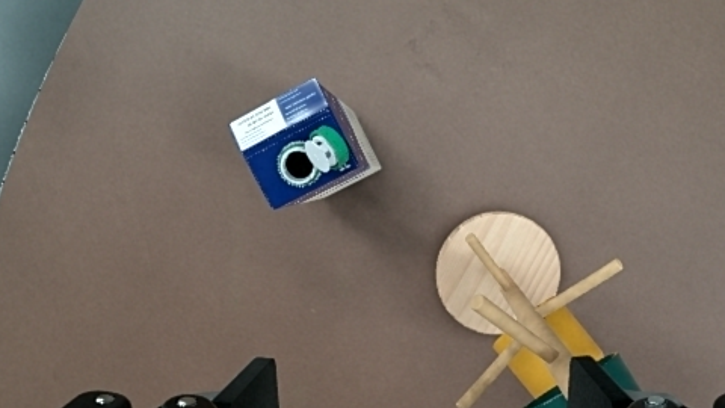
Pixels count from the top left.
How far forward, along the gripper's axis, is the wooden mug stand at x=493, y=263 from the tips of the jaws?
~274 millimetres
Give me the in-plane correction for aiming the gripper at the spot at pixel x=342, y=97.
left: 94 millimetres and up: 155 millimetres
Q: lateral offset of the wooden mug stand at x=493, y=263 from the end effector's fingertips.
right: 56 millimetres
Is my end effector aligned on the spot at pixel x=503, y=280 inside 50 millimetres?
no
